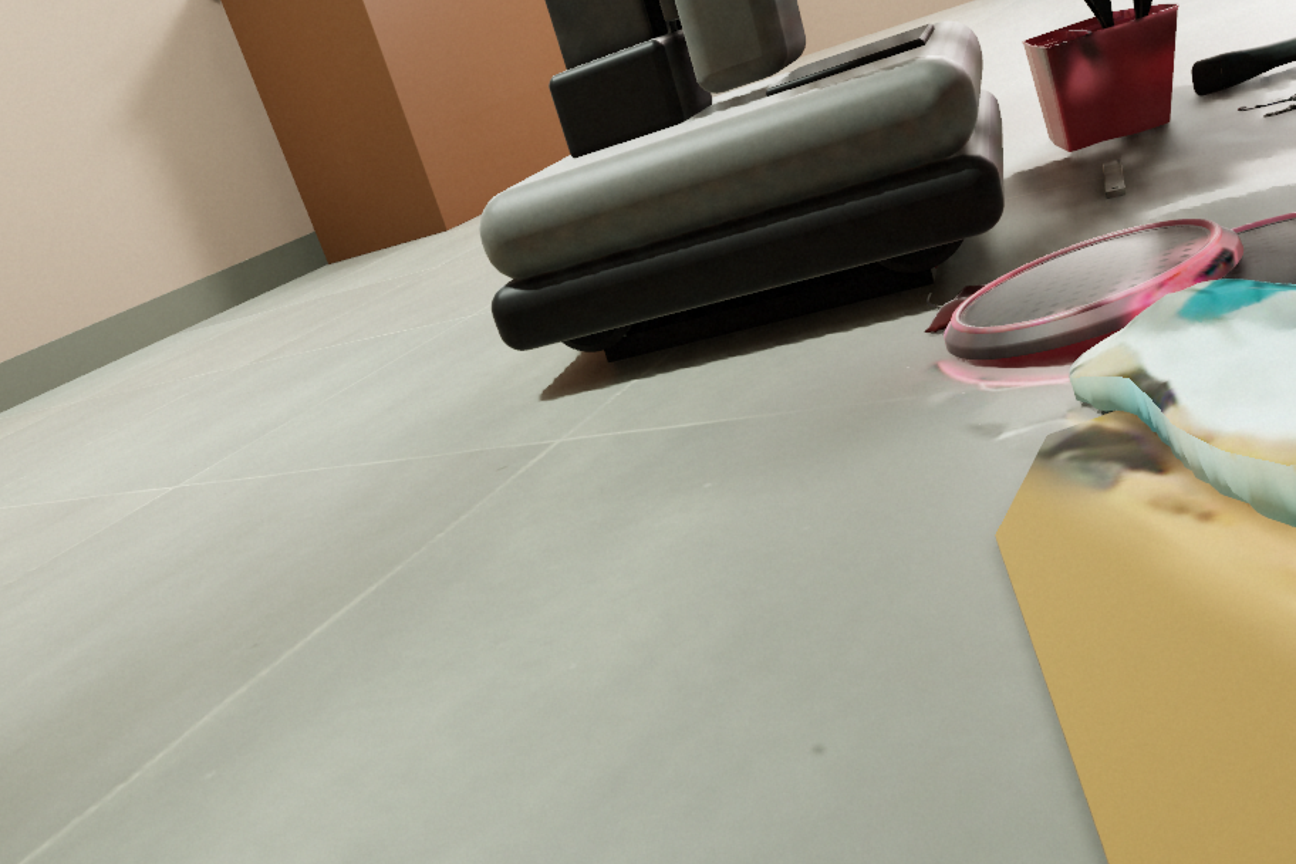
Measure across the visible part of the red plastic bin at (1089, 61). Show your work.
True span ~ 16.8 cm
Edge pixels: (1037, 97), (1175, 58)
Span in the image = sqrt((1175 - 1037)**2 + (97 - 58)**2) = 143 px
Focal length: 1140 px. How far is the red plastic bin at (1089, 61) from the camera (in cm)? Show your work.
Distance = focal length * true span / span in the image = 1140 * 16.8 / 143 = 133.9 cm
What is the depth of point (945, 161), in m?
0.963
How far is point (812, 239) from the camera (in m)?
1.009
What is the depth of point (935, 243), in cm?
98.8
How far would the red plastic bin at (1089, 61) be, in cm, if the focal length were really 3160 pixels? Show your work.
Distance = focal length * true span / span in the image = 3160 * 16.8 / 143 = 371.2 cm
